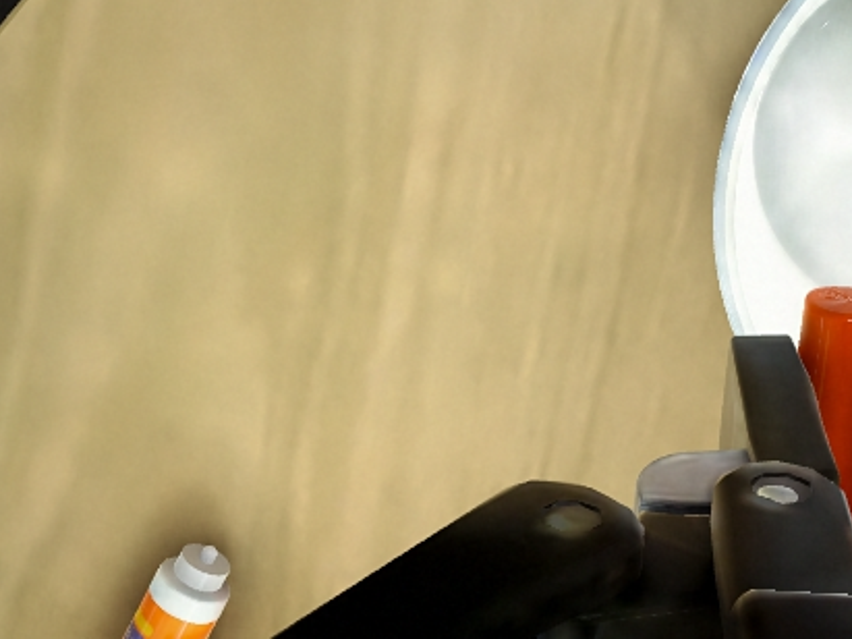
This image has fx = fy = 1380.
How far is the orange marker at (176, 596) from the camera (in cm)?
27.6
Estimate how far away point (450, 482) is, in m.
0.294
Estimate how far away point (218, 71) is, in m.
0.278
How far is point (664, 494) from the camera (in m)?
0.133
